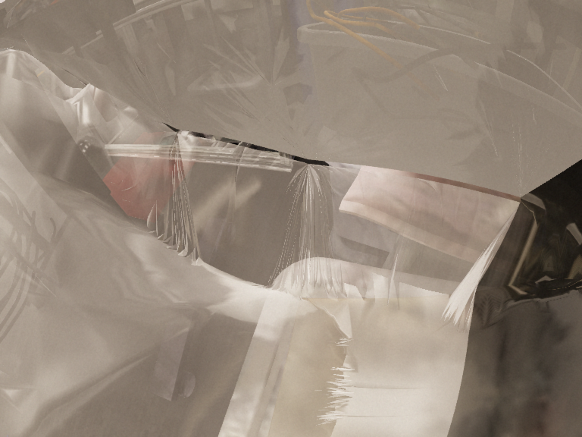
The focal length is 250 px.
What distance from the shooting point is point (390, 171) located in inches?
7.63

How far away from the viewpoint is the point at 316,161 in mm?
1067

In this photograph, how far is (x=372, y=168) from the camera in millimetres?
201

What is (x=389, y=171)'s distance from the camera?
0.636 ft

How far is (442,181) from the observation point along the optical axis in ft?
0.589

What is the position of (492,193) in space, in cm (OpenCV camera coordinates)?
(16.6, -2.1, 16.3)

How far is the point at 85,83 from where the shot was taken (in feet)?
0.347

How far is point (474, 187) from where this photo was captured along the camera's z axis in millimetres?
170

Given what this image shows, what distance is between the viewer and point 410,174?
7.47 inches

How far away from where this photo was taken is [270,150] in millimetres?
1128

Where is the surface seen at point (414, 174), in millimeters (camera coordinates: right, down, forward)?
(100, -36, 189)

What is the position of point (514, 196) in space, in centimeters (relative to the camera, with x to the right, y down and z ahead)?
(19.1, -1.8, 15.7)
